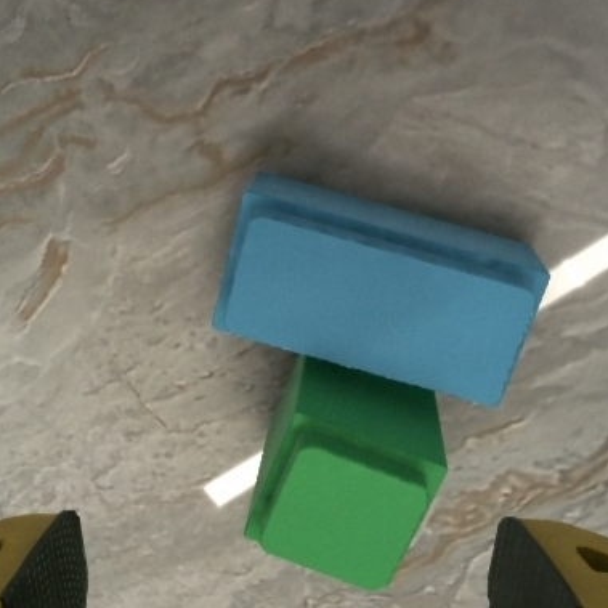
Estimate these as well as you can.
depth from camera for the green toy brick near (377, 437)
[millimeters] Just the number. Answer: 149
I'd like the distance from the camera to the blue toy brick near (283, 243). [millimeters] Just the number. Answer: 152
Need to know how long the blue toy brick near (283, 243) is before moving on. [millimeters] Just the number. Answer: 62
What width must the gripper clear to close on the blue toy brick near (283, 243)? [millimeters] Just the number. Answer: 36
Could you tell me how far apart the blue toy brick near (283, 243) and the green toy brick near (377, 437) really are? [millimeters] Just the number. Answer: 42
